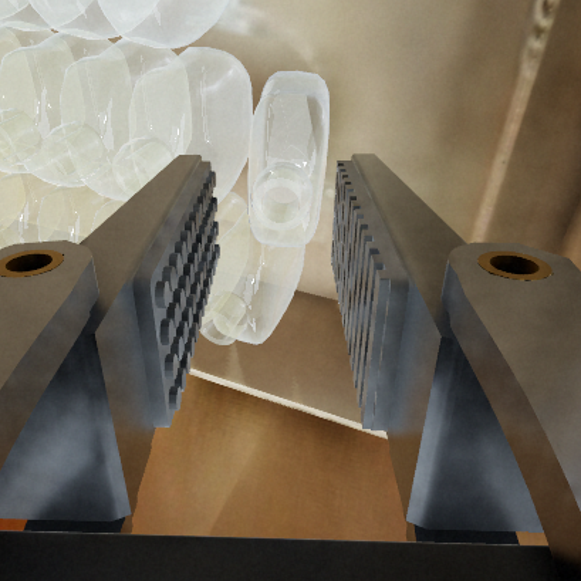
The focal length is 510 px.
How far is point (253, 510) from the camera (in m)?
0.130
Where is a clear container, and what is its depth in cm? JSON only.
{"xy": [284, 185], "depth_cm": 10.2}
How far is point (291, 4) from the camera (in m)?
0.124
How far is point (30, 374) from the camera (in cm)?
3.5
